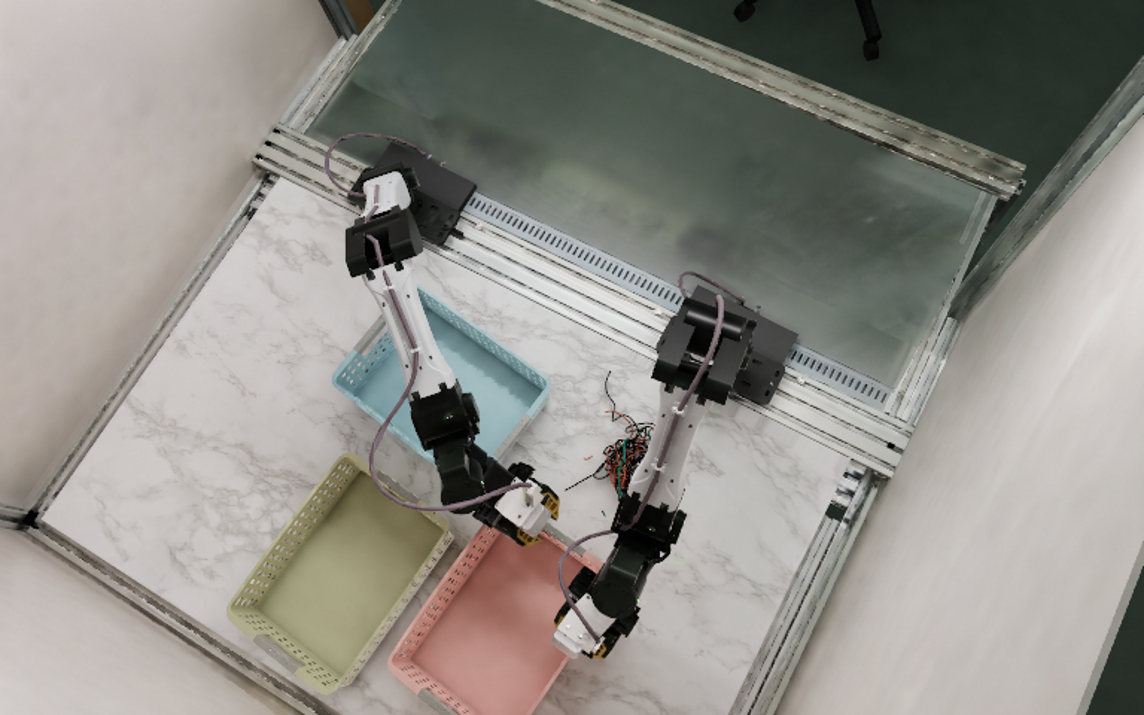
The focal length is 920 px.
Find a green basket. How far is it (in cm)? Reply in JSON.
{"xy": [356, 528], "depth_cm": 145.7}
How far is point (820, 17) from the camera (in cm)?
258.2
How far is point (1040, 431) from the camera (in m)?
0.73
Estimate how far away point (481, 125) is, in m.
1.66
